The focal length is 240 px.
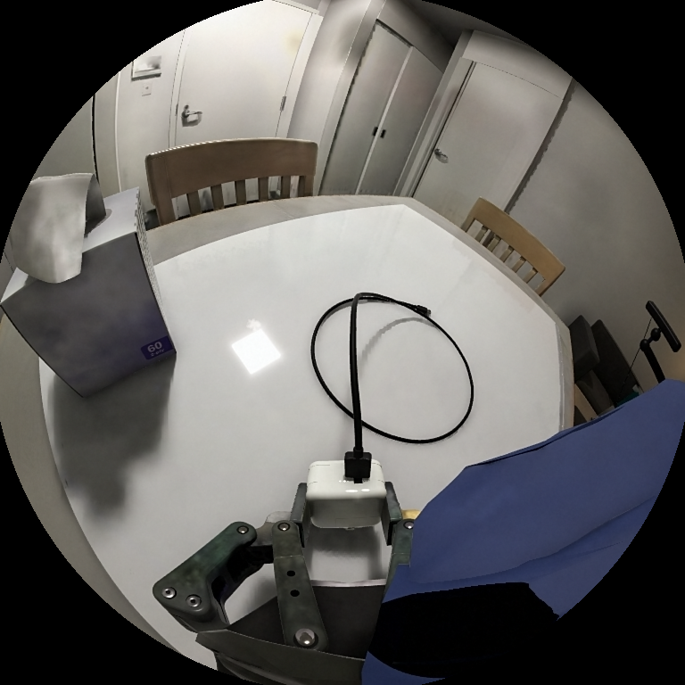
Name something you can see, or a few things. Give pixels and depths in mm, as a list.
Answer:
- white power adapter (327, 500): 109 mm
- chair (162, 180): 278 mm
- black cable (419, 309): 321 mm
- tissue box (99, 350): 121 mm

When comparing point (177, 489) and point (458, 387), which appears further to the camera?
point (458, 387)

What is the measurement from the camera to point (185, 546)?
0.330 ft

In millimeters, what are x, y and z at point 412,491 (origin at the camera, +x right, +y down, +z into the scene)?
(59, 127, 173)

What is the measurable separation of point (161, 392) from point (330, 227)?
376 mm

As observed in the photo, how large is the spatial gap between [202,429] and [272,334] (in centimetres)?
11.4

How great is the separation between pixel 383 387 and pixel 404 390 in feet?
0.075

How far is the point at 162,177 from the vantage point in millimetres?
275

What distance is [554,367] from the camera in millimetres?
359

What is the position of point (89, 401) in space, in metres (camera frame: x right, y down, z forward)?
(-0.230, 0.054, 0.129)

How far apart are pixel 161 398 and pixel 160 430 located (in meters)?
0.029

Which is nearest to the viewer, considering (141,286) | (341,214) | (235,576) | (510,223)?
(235,576)

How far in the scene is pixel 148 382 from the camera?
16.4cm

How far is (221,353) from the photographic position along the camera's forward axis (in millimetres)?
205

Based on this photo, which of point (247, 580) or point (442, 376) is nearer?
point (247, 580)

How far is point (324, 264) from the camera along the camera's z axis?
331 millimetres

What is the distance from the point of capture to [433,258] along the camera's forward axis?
0.457 m

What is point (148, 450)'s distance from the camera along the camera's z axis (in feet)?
0.435
